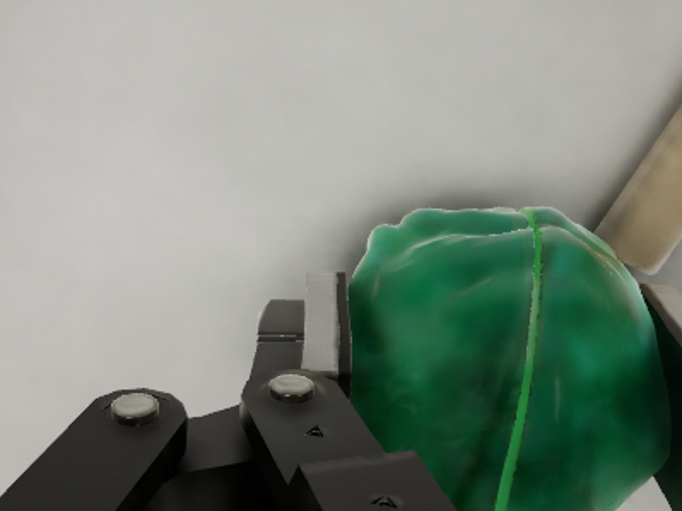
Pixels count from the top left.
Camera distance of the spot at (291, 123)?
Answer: 17.2 centimetres
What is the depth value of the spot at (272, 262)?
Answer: 18.1 centimetres
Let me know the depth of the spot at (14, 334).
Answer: 18.5 centimetres
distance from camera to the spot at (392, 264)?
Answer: 15.6 centimetres
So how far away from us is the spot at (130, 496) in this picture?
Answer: 10.4 centimetres
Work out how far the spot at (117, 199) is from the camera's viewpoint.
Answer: 17.6 centimetres
